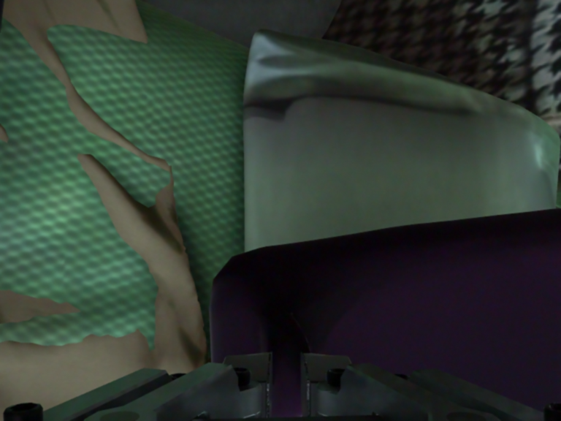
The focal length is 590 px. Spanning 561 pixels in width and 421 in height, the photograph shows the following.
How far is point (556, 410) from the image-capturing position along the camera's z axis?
83 millimetres

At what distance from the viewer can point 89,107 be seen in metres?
0.30

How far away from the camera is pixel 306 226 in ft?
1.20

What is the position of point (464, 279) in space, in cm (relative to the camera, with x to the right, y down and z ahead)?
(7.5, 2.8, 23.9)

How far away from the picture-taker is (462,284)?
0.24 m

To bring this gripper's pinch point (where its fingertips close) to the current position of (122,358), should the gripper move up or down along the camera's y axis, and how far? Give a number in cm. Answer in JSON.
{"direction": "down", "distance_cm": 2.5}

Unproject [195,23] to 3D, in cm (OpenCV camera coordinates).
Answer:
(-7.6, -16.7, 52.5)

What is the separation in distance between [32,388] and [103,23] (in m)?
0.19

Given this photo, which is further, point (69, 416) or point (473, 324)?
point (473, 324)

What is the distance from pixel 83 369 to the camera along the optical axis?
0.954ft

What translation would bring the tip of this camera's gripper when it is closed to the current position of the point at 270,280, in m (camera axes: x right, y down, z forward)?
(-0.005, -0.026, 0.009)

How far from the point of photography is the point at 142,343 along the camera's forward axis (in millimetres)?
310

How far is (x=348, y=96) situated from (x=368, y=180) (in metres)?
0.06

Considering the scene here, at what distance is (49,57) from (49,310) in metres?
0.12

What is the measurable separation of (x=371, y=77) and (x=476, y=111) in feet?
0.34

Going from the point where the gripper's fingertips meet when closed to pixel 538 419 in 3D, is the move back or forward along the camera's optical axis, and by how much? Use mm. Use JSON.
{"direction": "back", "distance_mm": 111}

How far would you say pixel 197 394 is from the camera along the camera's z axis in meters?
0.11

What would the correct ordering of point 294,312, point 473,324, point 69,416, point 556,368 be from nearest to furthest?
1. point 69,416
2. point 294,312
3. point 473,324
4. point 556,368

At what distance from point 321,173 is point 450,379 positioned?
0.887 ft

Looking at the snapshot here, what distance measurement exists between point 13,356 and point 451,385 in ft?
0.75

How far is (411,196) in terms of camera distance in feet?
1.35

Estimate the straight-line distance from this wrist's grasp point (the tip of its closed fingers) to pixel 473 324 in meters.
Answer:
0.09

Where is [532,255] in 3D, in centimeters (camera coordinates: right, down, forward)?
(11.1, 2.0, 26.0)

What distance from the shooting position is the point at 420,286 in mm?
229

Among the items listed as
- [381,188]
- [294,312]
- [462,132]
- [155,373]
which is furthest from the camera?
[462,132]
